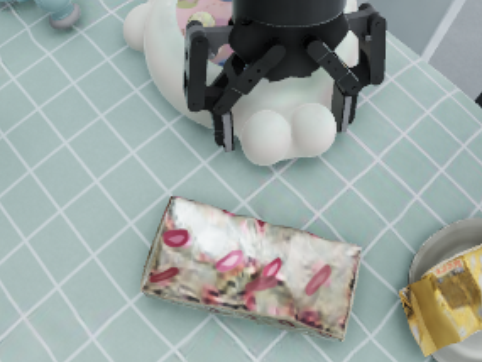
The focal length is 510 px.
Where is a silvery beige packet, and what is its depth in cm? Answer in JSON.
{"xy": [242, 278], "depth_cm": 34.8}
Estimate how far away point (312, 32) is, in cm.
32.5
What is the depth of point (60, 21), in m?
0.414
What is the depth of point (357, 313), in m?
0.384
